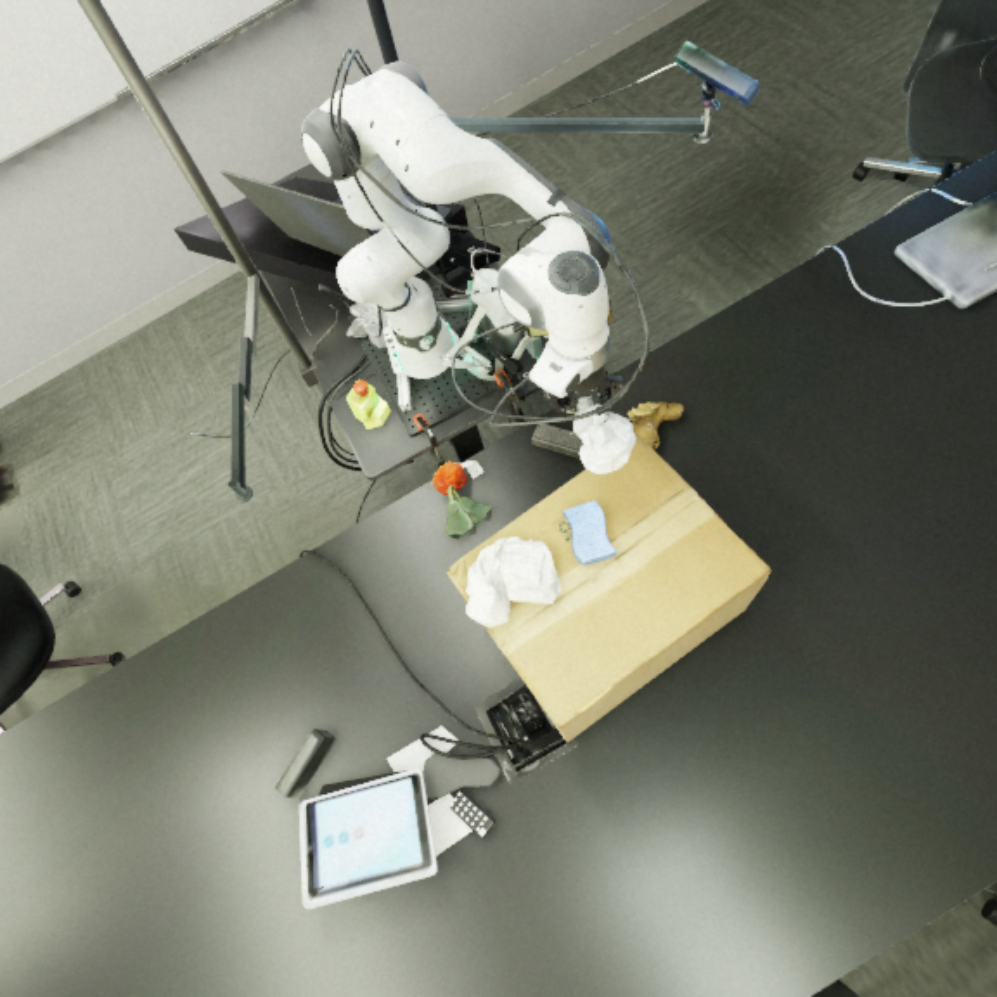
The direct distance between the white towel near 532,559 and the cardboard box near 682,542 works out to eleven inches.
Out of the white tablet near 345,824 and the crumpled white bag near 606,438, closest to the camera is the crumpled white bag.
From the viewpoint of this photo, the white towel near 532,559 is forty-six inches away.
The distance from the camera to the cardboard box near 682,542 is forty-six inches.
